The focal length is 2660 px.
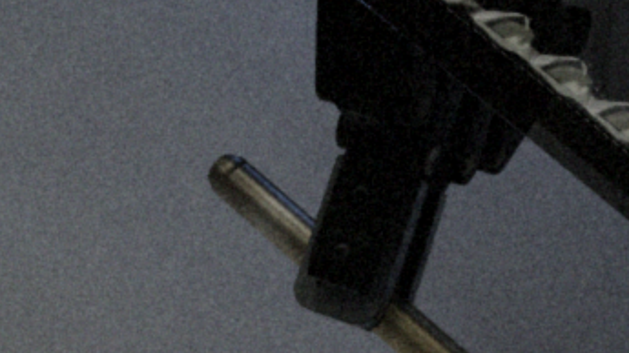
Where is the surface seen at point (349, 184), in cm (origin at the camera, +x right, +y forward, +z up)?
(0.8, 61.0, -0.2)

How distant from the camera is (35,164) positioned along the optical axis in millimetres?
832

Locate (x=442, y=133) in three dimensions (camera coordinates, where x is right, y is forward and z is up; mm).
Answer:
(29, 611, 10)

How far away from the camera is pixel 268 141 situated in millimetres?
842

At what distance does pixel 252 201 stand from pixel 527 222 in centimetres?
19.9

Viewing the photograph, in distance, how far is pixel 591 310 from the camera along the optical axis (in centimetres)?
78.2

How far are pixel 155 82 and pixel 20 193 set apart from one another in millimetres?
68

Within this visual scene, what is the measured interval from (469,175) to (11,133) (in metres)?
0.251

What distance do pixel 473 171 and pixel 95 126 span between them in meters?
0.240

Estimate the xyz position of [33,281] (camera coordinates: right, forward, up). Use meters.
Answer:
(-0.083, 0.790, -0.031)

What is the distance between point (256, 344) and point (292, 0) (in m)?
0.169

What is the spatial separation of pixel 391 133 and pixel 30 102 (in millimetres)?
278

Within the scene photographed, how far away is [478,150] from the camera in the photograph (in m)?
0.632

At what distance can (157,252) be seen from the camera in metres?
0.801

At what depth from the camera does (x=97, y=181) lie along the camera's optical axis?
0.826 metres

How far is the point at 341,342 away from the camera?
771 millimetres

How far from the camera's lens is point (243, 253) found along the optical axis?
80.0cm

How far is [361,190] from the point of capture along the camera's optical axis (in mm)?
609
